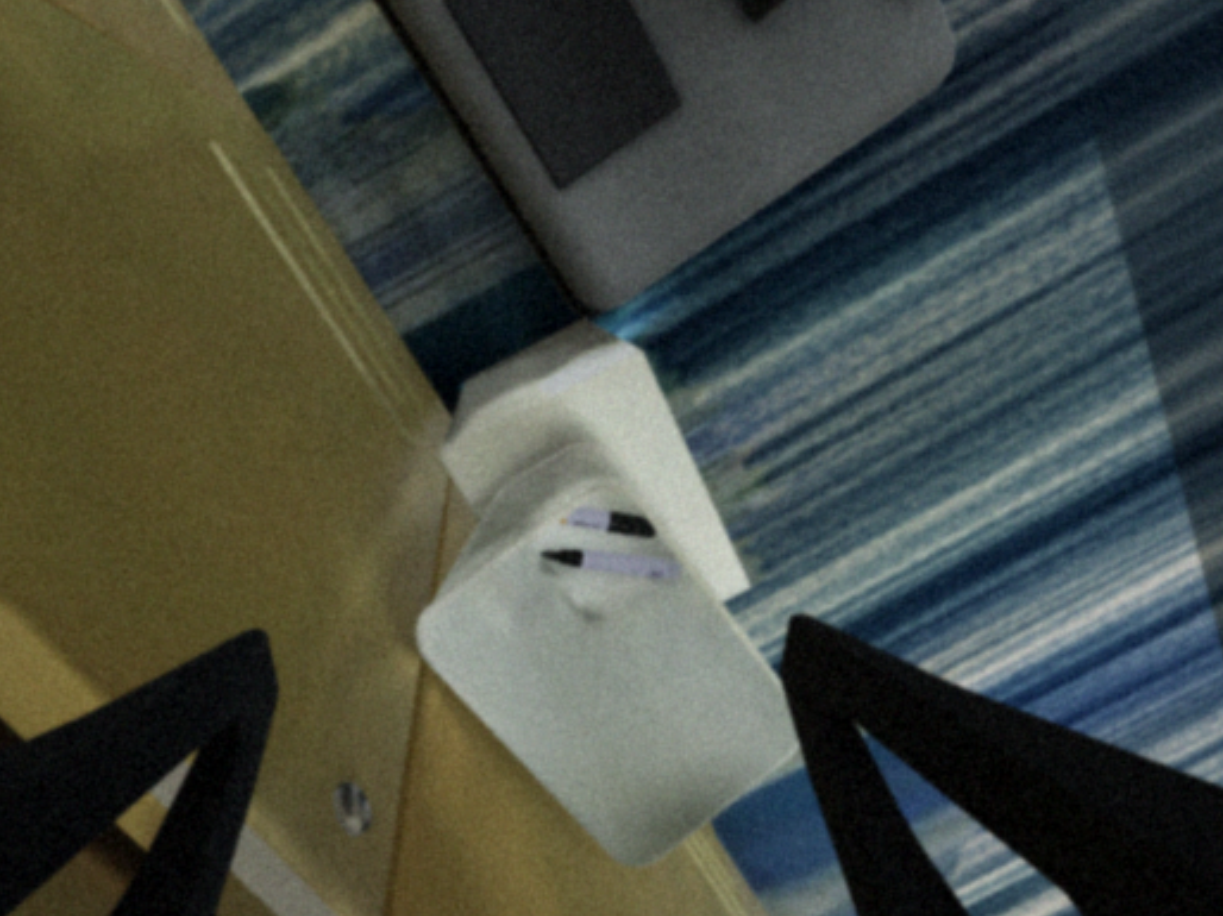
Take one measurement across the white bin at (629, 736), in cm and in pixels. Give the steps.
Real size ≈ 24.7 cm
Opposite edges: (485, 514), (720, 813)
Size in the image = sqrt((720 - 485)^2 + (813 - 514)^2) = 380 px
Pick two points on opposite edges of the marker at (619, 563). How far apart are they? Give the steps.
Real size ≈ 12.1 cm
Opposite edges: (540, 554), (680, 570)
Size in the image = sqrt((680 - 540)^2 + (570 - 554)^2) = 141 px
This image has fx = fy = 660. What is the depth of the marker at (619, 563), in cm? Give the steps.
Distance from the camera = focal length * real size / size in the image = 660 * 12.1 / 141 = 56.6 cm
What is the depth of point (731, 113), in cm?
66.8
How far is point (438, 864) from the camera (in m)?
0.273
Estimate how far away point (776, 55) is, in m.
0.656
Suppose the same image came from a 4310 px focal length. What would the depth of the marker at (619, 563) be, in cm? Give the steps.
Distance from the camera = focal length * real size / size in the image = 4310 * 12.1 / 141 = 369.9 cm
